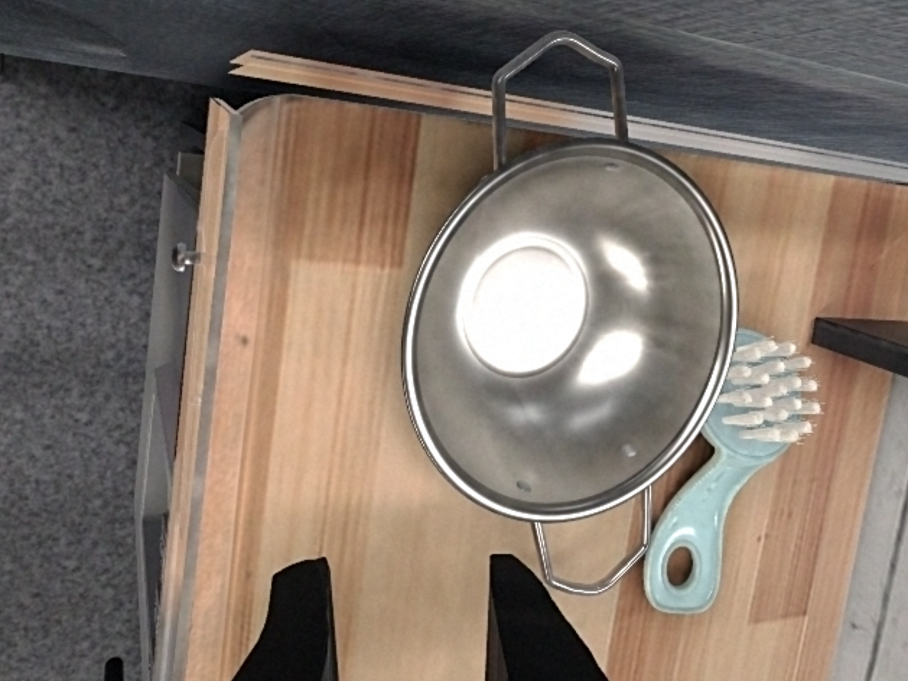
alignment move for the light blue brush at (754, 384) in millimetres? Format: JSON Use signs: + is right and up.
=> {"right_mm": 105, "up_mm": 24}
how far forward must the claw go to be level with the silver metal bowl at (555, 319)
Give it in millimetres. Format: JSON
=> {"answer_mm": 79}
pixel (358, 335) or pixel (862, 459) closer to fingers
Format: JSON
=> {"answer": "pixel (358, 335)"}
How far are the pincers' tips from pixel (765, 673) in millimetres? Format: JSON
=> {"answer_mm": 206}
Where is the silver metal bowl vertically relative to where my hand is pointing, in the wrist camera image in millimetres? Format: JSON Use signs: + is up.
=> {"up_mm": 45}
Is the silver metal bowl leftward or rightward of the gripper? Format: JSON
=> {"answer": "right"}
